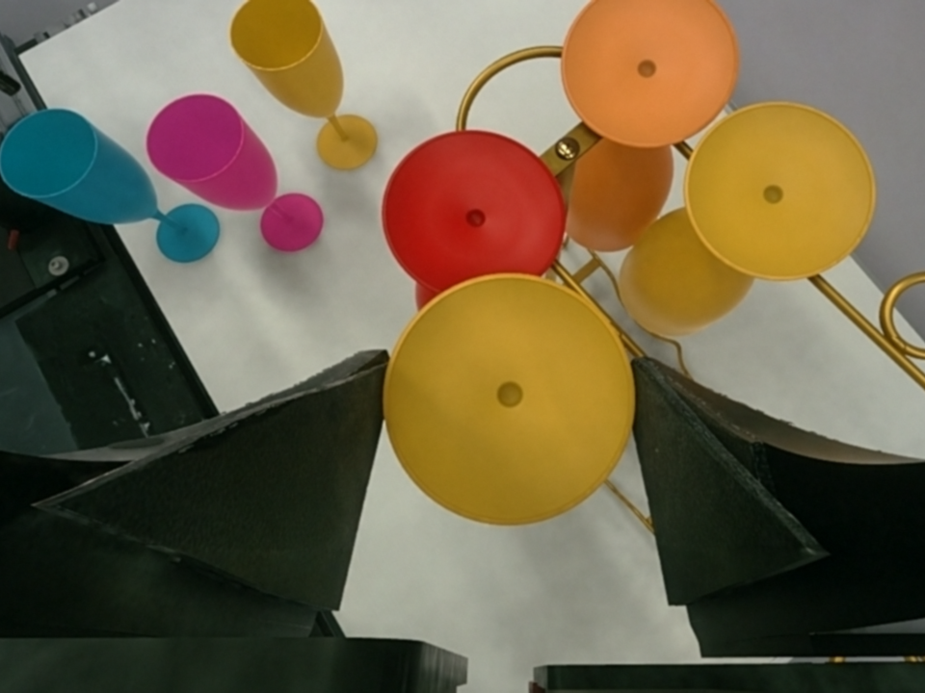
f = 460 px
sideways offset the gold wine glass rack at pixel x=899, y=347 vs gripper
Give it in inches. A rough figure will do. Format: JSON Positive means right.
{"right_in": 6}
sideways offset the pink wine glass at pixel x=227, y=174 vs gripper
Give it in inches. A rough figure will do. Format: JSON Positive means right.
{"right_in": -10}
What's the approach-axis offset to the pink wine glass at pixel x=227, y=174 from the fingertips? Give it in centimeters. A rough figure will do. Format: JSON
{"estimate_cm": 27}
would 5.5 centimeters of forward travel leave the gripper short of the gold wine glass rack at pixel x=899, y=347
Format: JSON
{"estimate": false}
